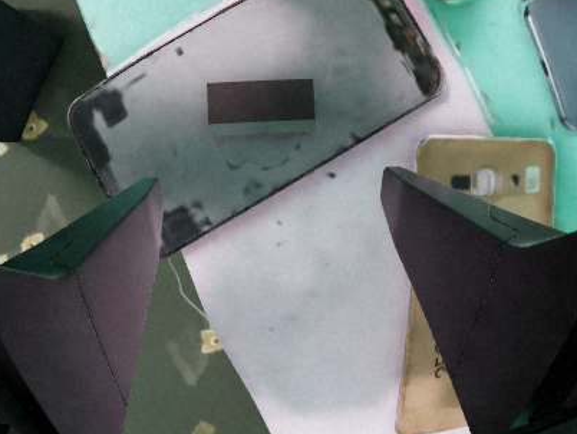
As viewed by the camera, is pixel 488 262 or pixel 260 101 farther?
pixel 260 101

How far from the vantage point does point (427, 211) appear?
0.090 metres

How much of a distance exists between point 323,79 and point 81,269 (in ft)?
0.442

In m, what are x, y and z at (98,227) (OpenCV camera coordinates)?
(-0.035, 0.003, 0.075)

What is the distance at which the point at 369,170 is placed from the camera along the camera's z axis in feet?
0.607

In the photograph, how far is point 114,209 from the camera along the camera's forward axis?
84 millimetres

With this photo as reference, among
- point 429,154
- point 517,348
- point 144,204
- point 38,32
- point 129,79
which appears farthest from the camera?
point 38,32

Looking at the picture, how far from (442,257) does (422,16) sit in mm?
139

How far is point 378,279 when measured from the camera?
193 millimetres

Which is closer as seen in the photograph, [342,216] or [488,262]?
[488,262]

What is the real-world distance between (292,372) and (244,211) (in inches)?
3.20

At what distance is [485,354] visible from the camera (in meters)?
0.073

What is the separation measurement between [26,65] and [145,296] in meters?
0.423

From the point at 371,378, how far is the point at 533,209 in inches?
4.59

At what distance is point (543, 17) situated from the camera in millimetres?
179

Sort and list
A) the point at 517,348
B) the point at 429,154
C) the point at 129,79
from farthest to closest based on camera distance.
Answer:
1. the point at 429,154
2. the point at 129,79
3. the point at 517,348

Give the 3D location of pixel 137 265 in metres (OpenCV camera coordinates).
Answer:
(-0.032, 0.011, 0.087)

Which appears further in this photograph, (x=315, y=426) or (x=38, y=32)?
(x=38, y=32)

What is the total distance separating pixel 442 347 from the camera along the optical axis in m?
0.089

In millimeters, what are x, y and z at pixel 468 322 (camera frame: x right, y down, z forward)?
(35, 21, 79)

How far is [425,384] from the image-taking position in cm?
20.3

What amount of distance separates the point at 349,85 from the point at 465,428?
196 millimetres

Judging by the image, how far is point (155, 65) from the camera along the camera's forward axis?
163 millimetres
